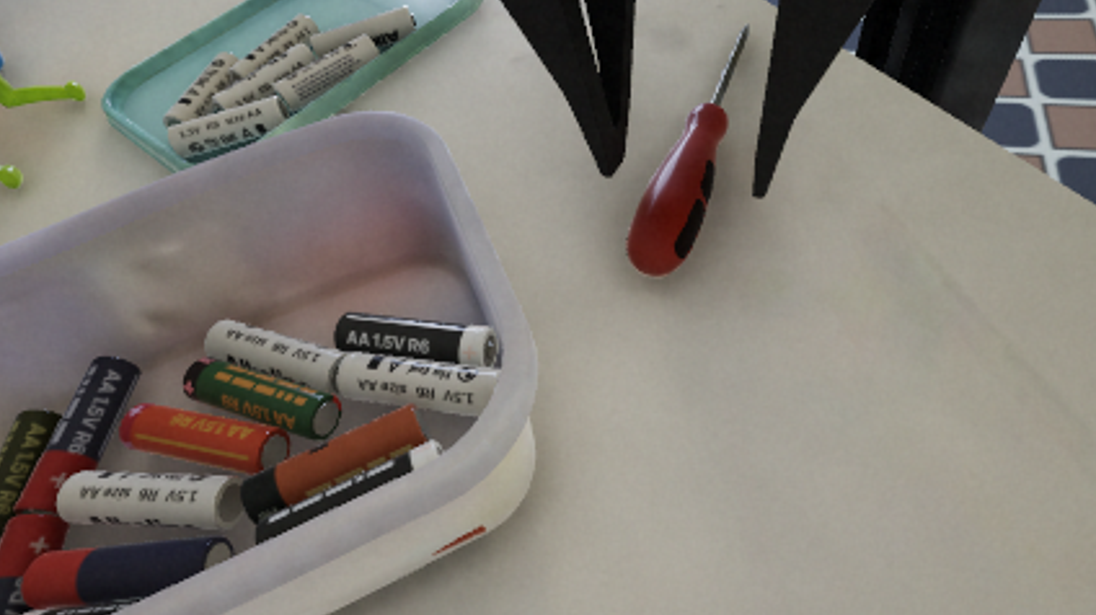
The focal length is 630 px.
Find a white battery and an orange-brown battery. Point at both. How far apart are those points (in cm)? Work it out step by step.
White battery: pixel (78, 494), depth: about 17.3 cm
Orange-brown battery: pixel (293, 471), depth: about 16.7 cm
Difference across the image: about 6.2 cm
Depth difference = 17.3 - 16.7 = 0.6 cm
Total distance = sqrt(difference across the image^2 + depth difference^2) = sqrt(6.2^2 + 0.6^2) = 6.2 cm
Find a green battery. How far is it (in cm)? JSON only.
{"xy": [288, 409], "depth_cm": 17.9}
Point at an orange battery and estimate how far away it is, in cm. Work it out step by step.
Location: (233, 450)
Edges: (199, 464), (209, 414)
Size in pixels = sqrt((209 - 199)^2 + (464 - 414)^2) = 51 px
Actual size: about 1.4 cm
Depth = focal length * actual size / size in pixels = 630 * 1.4 / 51 = 17.3 cm
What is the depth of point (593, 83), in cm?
17.7
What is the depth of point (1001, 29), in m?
0.561
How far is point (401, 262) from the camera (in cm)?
22.6
